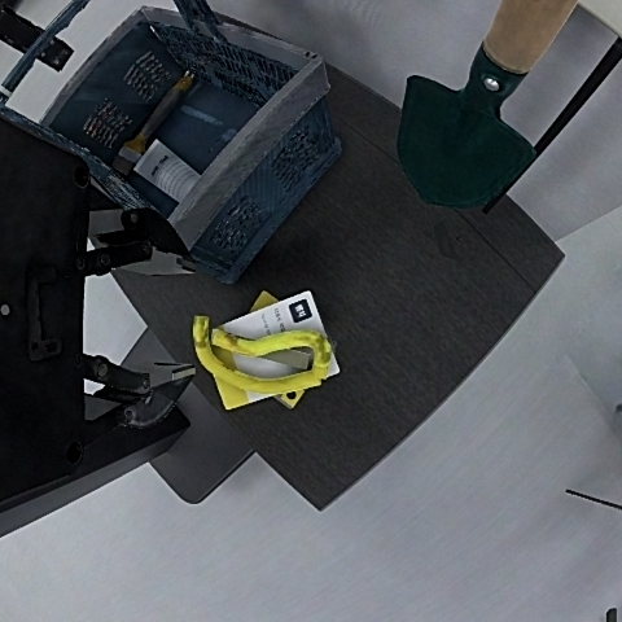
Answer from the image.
Is the white card at (288, 312) right of the gripper or left of it? -> right
Is point (169, 139) right of the gripper or left of it? -> left
Is point (302, 35) right of the gripper or left of it? -> right
Range to the white card at (288, 312)? Roughly is fine. Write numbers in words. -> twenty-seven centimetres
